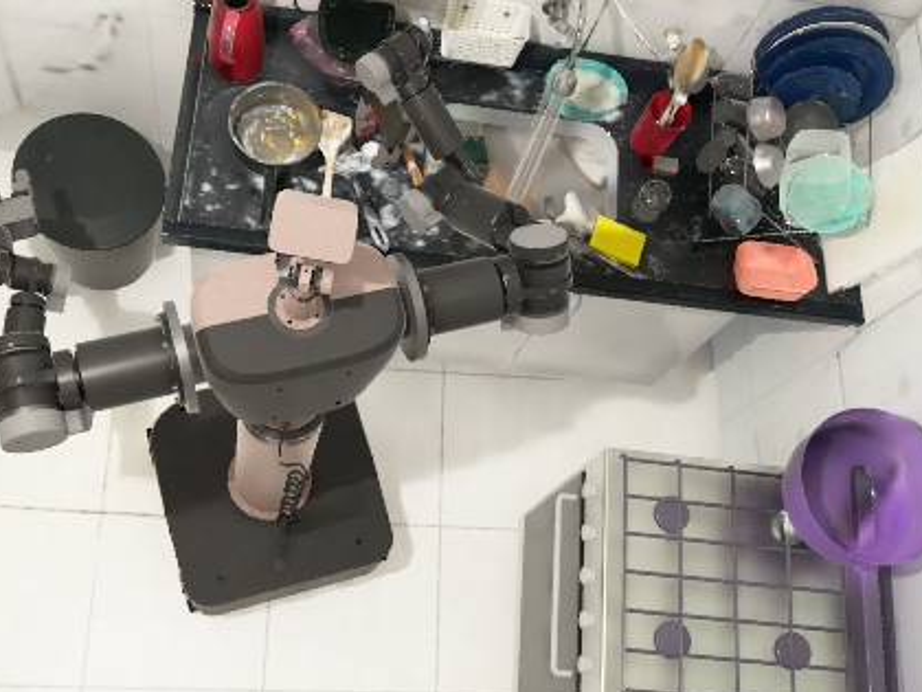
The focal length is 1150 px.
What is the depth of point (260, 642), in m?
2.771
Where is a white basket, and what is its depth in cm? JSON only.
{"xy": [477, 36], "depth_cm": 228.3}
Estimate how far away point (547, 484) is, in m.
3.001
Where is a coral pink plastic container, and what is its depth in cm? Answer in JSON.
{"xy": [789, 282], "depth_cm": 241.0}
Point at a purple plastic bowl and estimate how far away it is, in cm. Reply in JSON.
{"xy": [920, 469], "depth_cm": 218.2}
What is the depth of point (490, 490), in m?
2.972
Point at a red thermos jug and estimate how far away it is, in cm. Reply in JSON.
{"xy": [231, 29], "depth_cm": 215.7}
